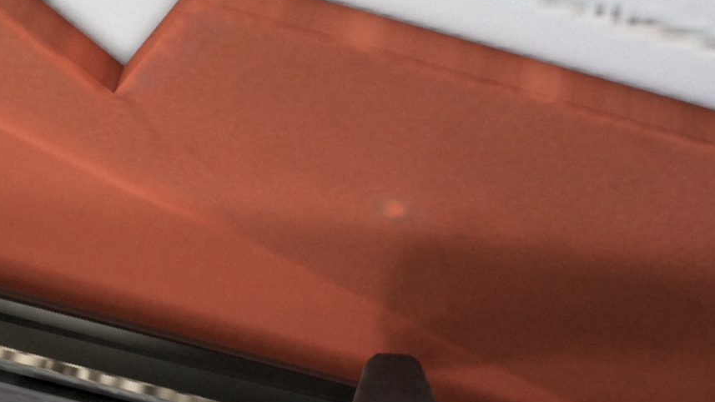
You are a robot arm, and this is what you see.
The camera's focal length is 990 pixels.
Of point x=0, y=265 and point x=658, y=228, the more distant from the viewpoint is point x=0, y=265.
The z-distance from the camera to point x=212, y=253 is 89 mm.
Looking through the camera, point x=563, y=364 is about 95 mm away.
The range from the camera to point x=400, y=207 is 75 mm.
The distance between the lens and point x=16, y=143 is 78 mm.
